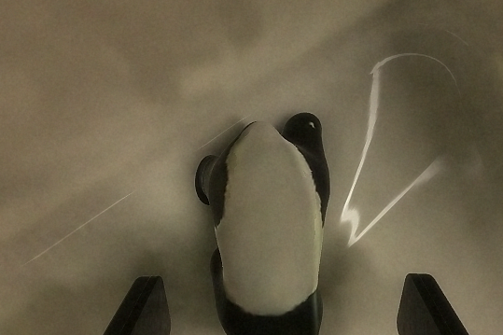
How far does the camera sit from the surface at [101, 316]? Answer: Maybe 5.3 inches.
What would it take, sideways and vertically, for the arm to point at the surface at [345, 14]? Answer: Jog 0.6 inches right and 2.9 inches up.
Report the horizontal and vertical correction that brings the gripper in line with the surface at [101, 316]. Answer: That's 2.8 inches left and 1.0 inches down.
What lateral offset do the fingertips have to make up to be aligned with the surface at [409, 261]? Answer: That's 1.8 inches right.
